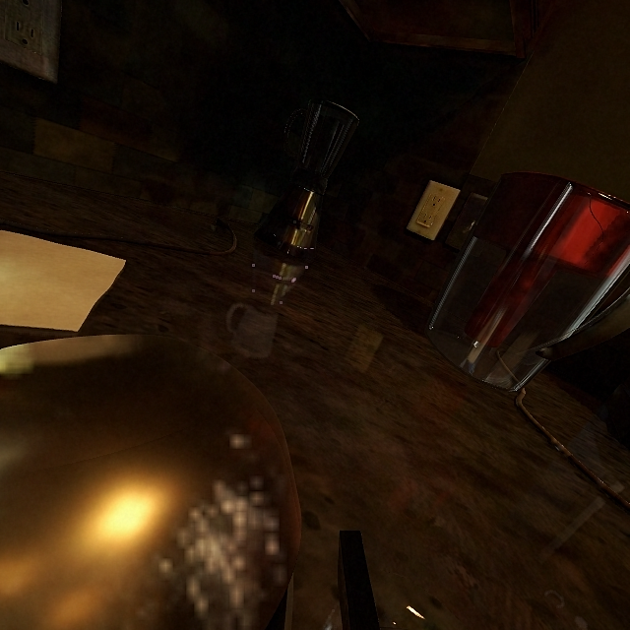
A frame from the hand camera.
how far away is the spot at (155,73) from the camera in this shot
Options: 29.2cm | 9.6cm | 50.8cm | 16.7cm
50.8cm
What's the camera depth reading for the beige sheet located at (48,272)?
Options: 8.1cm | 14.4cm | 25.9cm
25.9cm
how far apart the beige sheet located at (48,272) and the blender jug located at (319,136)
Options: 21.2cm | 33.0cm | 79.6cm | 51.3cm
51.3cm
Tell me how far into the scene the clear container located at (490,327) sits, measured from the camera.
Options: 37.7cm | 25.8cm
37.7cm
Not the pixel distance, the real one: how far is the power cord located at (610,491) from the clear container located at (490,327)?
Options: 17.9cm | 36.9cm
17.9cm
